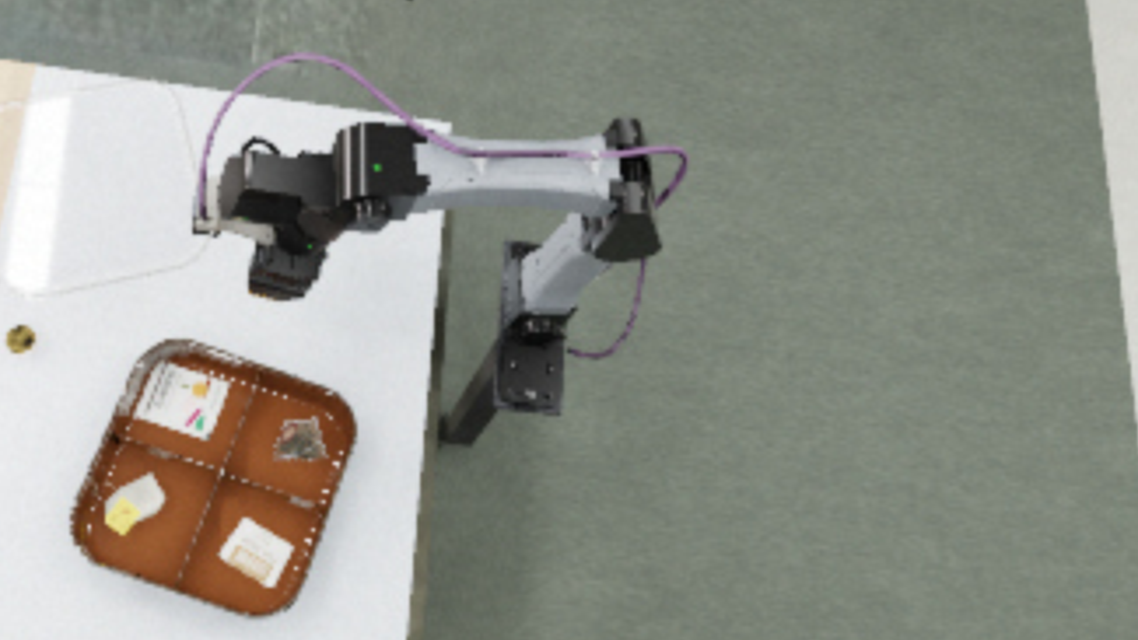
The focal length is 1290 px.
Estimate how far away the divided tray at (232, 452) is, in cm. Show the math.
Physical size ≈ 26.3 cm
Edge pixels: (171, 593), (254, 360)
Size in pixels = √((254 − 171)² + (593 − 360)²) = 247 px
Distance from the camera = focal length × physical size ÷ size in pixels = 1290 × 26.3 ÷ 247 = 137.4 cm
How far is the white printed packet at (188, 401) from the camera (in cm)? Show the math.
Physical size ≈ 8.6 cm
Edge pixels: (147, 388), (220, 412)
Size in pixels = √((220 − 147)² + (412 − 388)²) = 77 px
Distance from the camera = focal length × physical size ÷ size in pixels = 1290 × 8.6 ÷ 77 = 144.1 cm
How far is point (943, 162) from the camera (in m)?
2.435
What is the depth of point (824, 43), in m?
2.489
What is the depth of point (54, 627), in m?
1.357
